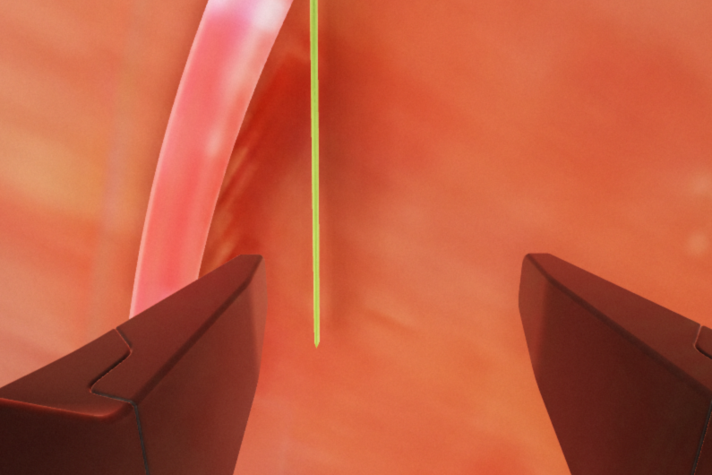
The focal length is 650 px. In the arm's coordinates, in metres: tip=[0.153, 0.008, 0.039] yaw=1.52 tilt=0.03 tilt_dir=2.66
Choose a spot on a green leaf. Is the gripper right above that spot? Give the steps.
Green leaf: pixel (313, 60)
Going straight down, the gripper lands at: (385, 228)
Offset right in the picture ≈ -0.014 m
Offset up in the picture ≈ 0.035 m
Picture right, in the arm's axes = (cos(yaw), sin(yaw)) = (cos(1.52), sin(1.52)) = (0.051, 0.999)
Picture up, in the arm's axes = (-sin(yaw), cos(yaw)) = (-0.999, 0.051)
Move = offset right · picture right + offset up · picture up = -0.014 · (0.051, 0.999) + 0.035 · (-0.999, 0.051) = (-0.036, -0.012) m
New position = tip + move = (0.153, 0.008) + (-0.036, -0.012) = (0.117, -0.004) m
Distance to move = √((-0.036)² + (-0.012)²) = 0.038 m
Lined up (within 0.02 m)? 0.038 ≥ 0.02, so no
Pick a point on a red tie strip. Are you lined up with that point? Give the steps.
Red tie strip: pixel (228, 35)
Going straight down, the gripper lands at: (385, 228)
Offset right in the picture ≈ -0.027 m
Offset up in the picture ≈ 0.040 m
Picture right, in the arm's axes = (cos(yaw), sin(yaw)) = (cos(1.52), sin(1.52)) = (0.051, 0.999)
Picture up, in the arm's axes = (-sin(yaw), cos(yaw)) = (-0.999, 0.051)
Move = offset right · picture right + offset up · picture up = -0.027 · (0.051, 0.999) + 0.040 · (-0.999, 0.051) = (-0.041, -0.025) m
New position = tip + move = (0.153, 0.008) + (-0.041, -0.025) = (0.112, -0.017) m
Distance to move = √((-0.041)² + (-0.025)²) = 0.048 m
Lined up (within 0.02 m)? 0.048 ≥ 0.02, so no
